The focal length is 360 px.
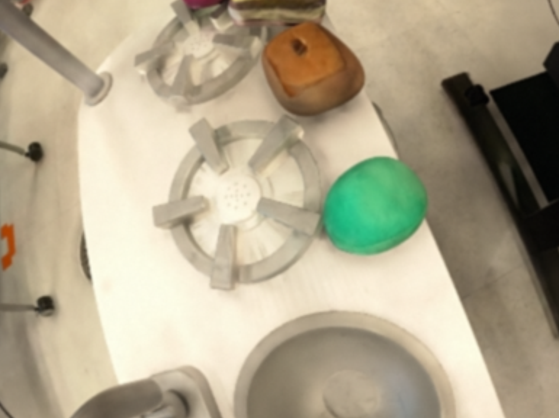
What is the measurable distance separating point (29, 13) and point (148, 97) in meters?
1.797

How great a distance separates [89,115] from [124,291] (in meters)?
0.206

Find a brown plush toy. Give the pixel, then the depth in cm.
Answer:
(308, 52), 23.5 cm

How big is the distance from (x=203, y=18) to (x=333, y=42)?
0.616ft

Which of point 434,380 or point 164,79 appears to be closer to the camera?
point 434,380

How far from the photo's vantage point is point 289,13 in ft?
0.922

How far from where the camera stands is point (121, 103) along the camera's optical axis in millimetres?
359

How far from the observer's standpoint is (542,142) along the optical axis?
1.905 feet

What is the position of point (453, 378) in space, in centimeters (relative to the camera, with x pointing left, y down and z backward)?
(-11.7, 12.1, -21.3)

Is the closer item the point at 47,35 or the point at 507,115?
the point at 47,35

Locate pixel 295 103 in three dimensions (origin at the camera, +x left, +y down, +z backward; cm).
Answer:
(-1.0, -7.2, -24.2)

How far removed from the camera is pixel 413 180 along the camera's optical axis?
210 mm

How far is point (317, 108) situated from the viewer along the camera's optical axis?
0.249 metres

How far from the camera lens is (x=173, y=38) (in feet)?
1.170

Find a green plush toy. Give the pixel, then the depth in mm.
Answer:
(360, 208), 201 mm

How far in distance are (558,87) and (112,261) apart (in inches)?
33.86

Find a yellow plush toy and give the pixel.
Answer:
[259,7]

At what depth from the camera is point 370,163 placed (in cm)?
21.2

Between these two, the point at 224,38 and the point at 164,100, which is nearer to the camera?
the point at 224,38

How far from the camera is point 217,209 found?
0.935ft
